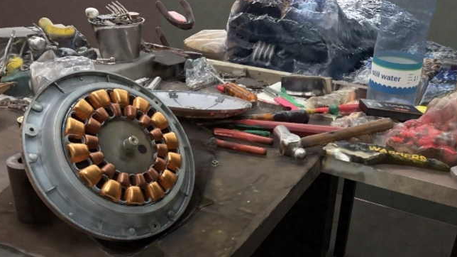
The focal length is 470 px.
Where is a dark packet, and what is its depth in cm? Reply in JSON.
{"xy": [356, 149], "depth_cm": 71.8}
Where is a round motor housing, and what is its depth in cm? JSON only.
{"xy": [140, 170], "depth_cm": 54.1}
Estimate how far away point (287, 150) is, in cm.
71.5
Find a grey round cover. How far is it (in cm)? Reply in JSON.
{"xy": [238, 106], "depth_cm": 86.9}
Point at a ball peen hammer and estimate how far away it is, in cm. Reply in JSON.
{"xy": [293, 149], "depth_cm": 70.9}
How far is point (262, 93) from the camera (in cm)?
94.1
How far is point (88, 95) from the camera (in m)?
0.520
